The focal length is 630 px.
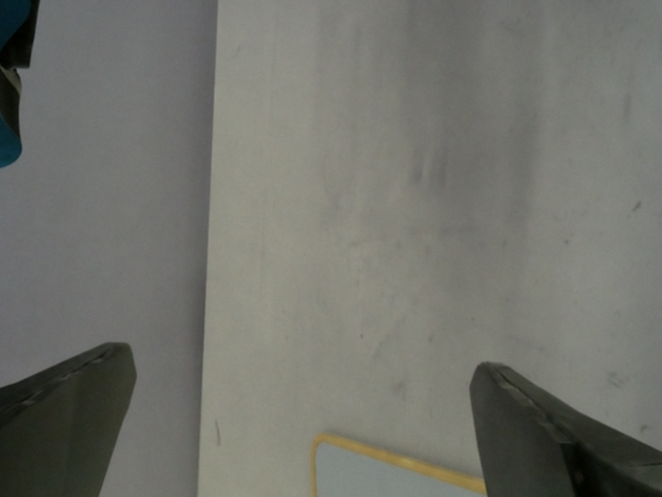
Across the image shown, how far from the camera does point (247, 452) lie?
0.571 metres

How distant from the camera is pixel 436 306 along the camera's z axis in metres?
0.339

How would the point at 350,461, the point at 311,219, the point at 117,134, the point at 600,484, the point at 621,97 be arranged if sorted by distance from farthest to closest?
the point at 117,134 → the point at 311,219 → the point at 350,461 → the point at 621,97 → the point at 600,484

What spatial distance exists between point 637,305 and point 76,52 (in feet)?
1.874

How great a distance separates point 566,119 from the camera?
0.872 ft

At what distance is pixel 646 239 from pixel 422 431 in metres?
0.167

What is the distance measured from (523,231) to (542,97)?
59 millimetres

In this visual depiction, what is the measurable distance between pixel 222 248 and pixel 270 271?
0.123m

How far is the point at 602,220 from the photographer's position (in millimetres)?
250

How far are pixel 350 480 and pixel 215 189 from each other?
355 millimetres

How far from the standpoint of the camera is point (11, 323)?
2.024ft

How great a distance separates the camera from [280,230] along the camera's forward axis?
1.686ft

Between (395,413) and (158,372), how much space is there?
398 mm

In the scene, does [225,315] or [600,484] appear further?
[225,315]

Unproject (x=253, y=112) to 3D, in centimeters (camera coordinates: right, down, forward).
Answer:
(-7.0, -12.3, 56.9)

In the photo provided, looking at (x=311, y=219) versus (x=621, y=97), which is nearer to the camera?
(x=621, y=97)

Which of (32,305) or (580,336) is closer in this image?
(580,336)

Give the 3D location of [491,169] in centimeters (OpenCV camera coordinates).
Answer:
(7.6, -3.8, 30.4)

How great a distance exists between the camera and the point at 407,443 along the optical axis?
14.17 inches

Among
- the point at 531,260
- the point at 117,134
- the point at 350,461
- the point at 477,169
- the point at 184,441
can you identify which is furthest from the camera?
the point at 184,441

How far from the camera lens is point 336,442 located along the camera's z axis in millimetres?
417

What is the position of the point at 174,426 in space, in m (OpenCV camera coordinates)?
(-0.177, 0.202, 0.710)

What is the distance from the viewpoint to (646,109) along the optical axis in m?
0.234
